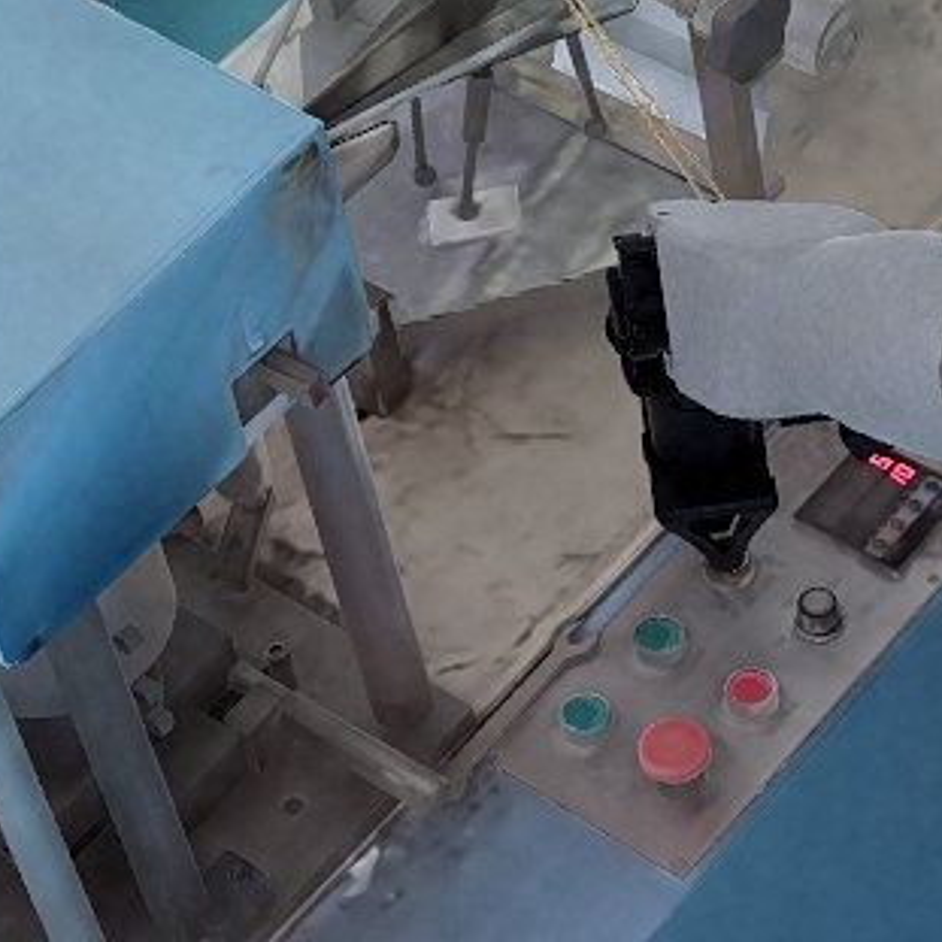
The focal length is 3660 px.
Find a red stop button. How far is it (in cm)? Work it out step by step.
Location: (679, 755)
Edges: (639, 751), (711, 751)
Apparent span = 711 - 639 = 72 px
Physical span ≈ 3.9 cm
Distance from the camera = focal length × physical span / apparent span = 3660 × 3.9 / 72 = 198.2 cm
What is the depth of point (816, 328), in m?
1.715
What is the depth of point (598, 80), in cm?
237.1
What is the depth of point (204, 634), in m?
2.044
